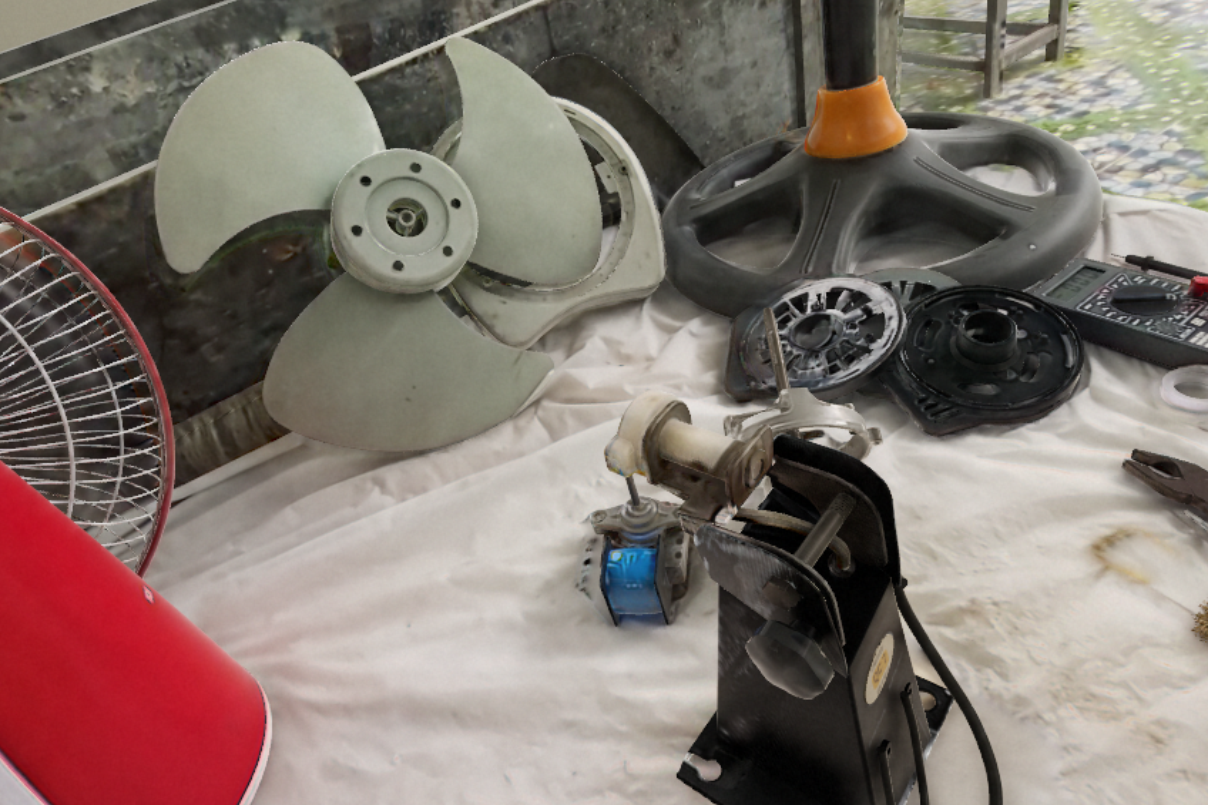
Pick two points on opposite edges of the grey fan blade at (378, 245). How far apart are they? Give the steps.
Real size: about 28.0 cm
Edge pixels: (375, 118), (384, 451)
Size in the image = sqrt((384 - 375)^2 + (451 - 118)^2) = 333 px
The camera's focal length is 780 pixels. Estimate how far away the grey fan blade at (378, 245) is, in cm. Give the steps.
Distance = focal length * real size / size in the image = 780 * 28.0 / 333 = 65.6 cm
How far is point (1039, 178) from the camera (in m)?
0.751
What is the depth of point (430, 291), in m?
0.636
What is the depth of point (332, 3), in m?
1.165
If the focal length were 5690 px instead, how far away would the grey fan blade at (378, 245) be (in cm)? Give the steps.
Distance = focal length * real size / size in the image = 5690 * 28.0 / 333 = 478.4 cm
